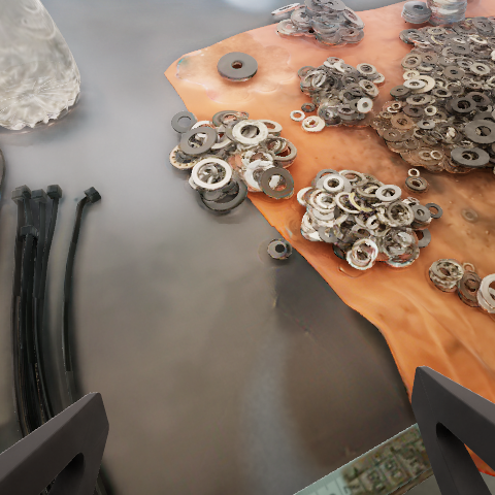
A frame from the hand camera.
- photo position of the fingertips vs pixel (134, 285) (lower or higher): Lower.
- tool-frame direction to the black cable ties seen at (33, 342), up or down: Down.
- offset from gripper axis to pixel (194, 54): 53 millimetres left / 112 millimetres up.
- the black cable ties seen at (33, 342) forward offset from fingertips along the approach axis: 88 millimetres.
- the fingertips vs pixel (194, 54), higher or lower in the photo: Lower.
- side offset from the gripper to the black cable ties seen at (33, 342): 122 millimetres left.
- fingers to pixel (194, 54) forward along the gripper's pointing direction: 297 millimetres.
